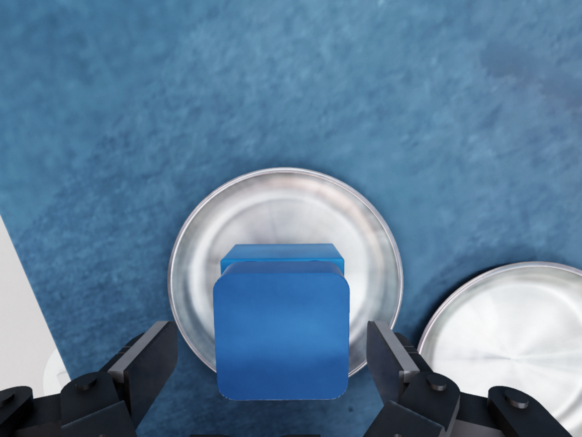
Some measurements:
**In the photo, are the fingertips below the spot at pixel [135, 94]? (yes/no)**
Yes

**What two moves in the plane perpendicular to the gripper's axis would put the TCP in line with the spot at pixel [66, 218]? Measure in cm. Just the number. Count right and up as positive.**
(-13.3, 4.9)

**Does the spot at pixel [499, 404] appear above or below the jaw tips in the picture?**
Below

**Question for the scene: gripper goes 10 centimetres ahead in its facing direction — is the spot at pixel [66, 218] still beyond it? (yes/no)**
No

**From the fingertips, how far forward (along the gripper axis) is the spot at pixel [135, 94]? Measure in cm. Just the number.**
5.1

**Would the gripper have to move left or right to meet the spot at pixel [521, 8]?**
right

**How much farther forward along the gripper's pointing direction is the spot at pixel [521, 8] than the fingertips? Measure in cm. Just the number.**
5.1

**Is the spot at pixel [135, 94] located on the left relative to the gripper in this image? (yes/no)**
Yes

